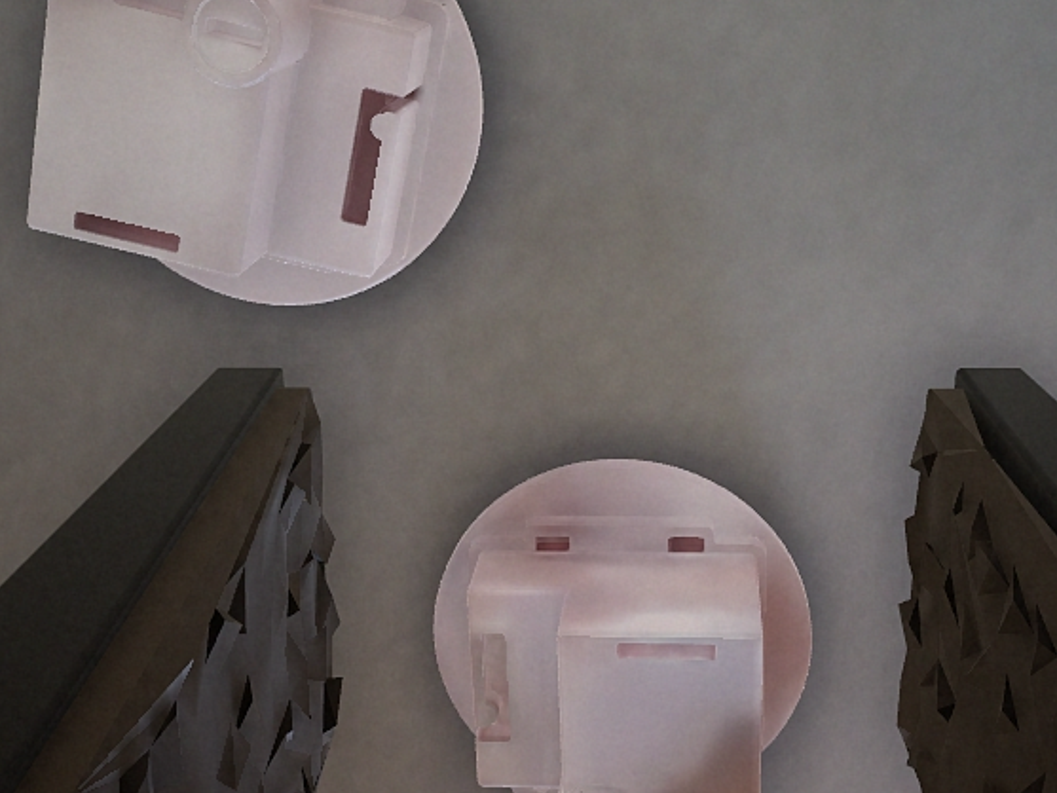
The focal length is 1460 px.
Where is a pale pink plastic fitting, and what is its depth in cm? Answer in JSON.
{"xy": [579, 676], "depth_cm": 9.9}
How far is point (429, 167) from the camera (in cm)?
10.3
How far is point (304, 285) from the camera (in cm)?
10.6
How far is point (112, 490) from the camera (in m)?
0.071
